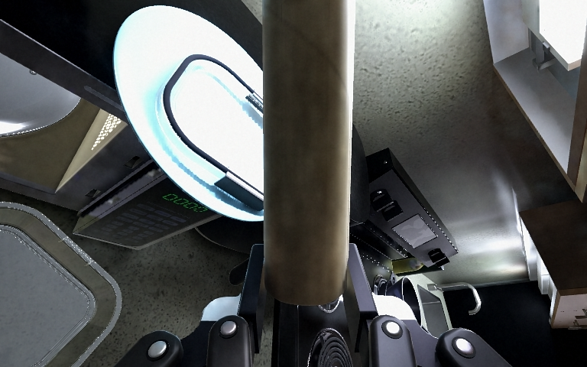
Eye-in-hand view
After going 15 inches forward, am I still short of pixel (157, 228)? no
After going 10 inches forward, am I still short of pixel (128, 313)? no
After going 12 inches forward, am I still short of pixel (165, 295)? no
So is pixel (157, 228) left of the fingers, or right of them? left
Pixel (128, 313): left or right of the hand? left
